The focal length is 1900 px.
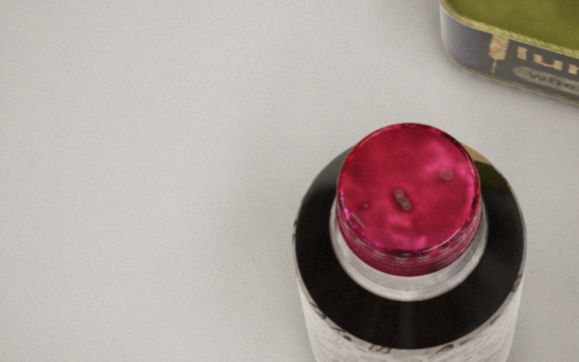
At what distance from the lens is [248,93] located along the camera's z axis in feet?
2.12

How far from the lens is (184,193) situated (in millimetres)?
636

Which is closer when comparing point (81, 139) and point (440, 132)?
point (440, 132)

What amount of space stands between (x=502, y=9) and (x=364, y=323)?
5.19 inches

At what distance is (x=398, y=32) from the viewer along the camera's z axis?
0.65 m

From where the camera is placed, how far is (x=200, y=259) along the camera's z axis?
24.73 inches

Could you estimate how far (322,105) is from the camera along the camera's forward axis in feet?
2.11

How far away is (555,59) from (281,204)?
103 mm

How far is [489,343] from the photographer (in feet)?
1.78

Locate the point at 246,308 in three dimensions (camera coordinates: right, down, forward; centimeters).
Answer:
(-1.4, 4.2, 62.1)

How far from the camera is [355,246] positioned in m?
0.50

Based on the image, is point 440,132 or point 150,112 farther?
point 150,112

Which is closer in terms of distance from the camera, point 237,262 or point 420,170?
point 420,170

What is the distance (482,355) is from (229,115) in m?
0.14

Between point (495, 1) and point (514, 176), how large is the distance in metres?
0.06

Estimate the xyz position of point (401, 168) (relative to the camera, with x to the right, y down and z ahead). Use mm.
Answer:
(29, -3, 492)

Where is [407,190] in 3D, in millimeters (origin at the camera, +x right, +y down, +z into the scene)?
(30, 2, 490)

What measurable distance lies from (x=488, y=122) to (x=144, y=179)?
117mm

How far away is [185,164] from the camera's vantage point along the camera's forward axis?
2.100 ft

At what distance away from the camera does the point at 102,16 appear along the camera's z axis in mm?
661

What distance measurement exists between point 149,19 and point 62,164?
0.197 ft
